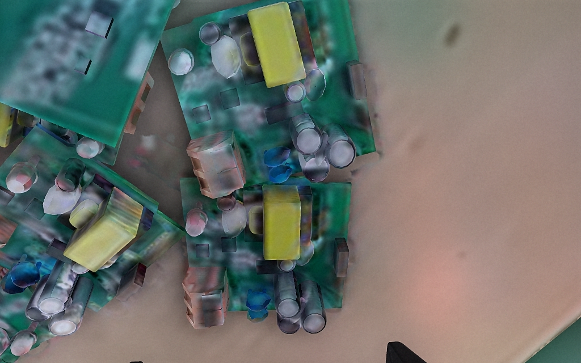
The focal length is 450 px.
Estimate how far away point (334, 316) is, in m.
0.15
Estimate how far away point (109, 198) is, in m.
0.11
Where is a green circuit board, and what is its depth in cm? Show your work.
Position in the image: (245, 266)
Edges: (187, 254), (349, 254)
Apparent span = 349 − 187 = 162 px
Real span ≈ 4.8 cm
Distance = focal length × real span ÷ apparent span = 450 × 4.8 ÷ 162 = 13.3 cm
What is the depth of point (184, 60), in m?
0.10
